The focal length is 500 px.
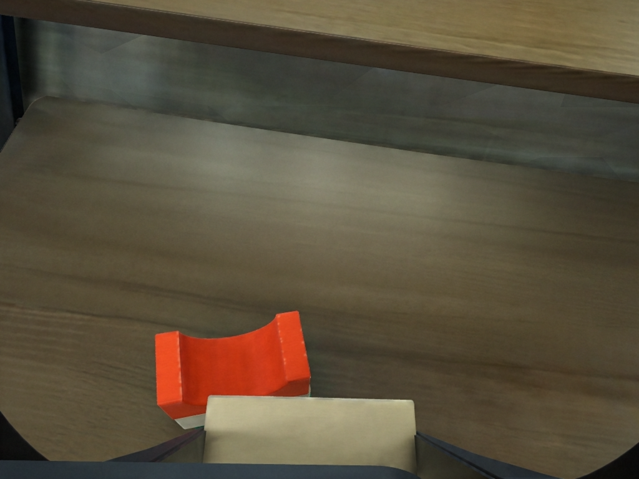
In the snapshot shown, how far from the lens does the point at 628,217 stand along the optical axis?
0.359 meters

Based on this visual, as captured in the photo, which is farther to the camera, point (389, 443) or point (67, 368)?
point (67, 368)

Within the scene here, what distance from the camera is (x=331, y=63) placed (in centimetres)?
36.6

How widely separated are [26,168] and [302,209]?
7.79 inches

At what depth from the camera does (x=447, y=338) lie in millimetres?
305

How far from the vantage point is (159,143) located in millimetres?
375

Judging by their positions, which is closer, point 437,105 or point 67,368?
point 67,368

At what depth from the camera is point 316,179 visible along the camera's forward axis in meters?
0.364

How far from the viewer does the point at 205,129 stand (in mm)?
384

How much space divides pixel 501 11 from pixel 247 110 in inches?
7.59

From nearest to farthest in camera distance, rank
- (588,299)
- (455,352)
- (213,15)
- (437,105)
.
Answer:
(213,15) → (455,352) → (588,299) → (437,105)

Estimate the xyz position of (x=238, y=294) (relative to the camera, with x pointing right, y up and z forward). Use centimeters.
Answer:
(-5.0, -3.4, 31.4)

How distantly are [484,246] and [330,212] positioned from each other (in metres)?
0.107

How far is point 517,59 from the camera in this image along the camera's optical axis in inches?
9.55

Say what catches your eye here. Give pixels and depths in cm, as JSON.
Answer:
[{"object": "red arch block", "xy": [181, 370], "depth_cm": 20.0}]

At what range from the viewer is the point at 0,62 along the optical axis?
1.184 feet

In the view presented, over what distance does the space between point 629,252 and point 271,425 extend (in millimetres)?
305

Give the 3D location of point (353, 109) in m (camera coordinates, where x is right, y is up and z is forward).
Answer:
(0.025, 0.097, 0.376)
